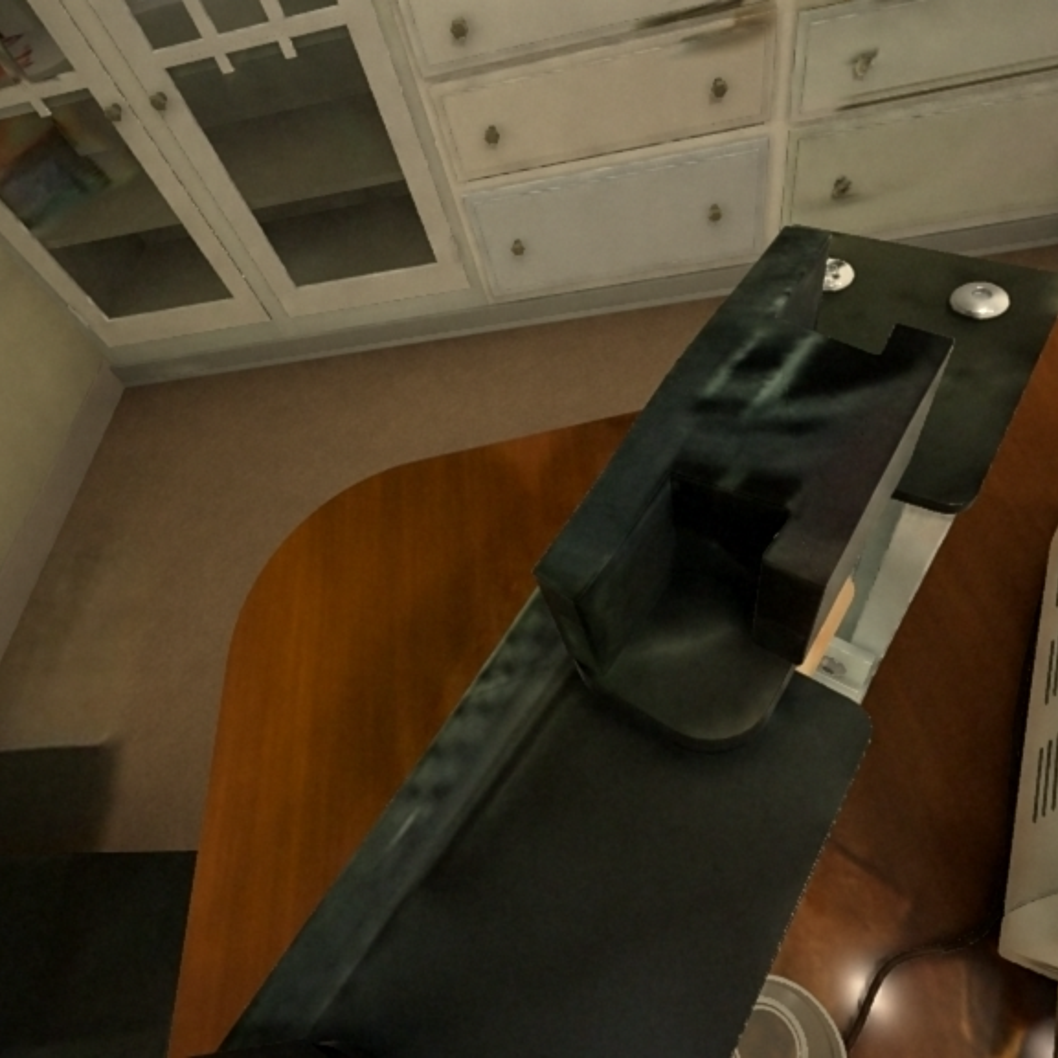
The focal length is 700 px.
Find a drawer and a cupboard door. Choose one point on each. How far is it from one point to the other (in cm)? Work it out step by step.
Drawer: at (627, 241), depth ~ 159.4 cm
Cupboard door: at (344, 193), depth ~ 154.5 cm
Difference in the image plane ~ 63.5 cm
Depth difference = 159.4 - 154.5 = 4.9 cm
Distance = sqrt(difference in the image plane**2 + depth difference**2) = sqrt(63.5**2 + 4.9**2) = 63.7 cm
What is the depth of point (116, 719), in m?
1.41
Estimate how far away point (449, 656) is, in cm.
46.6
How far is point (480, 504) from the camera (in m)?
0.53
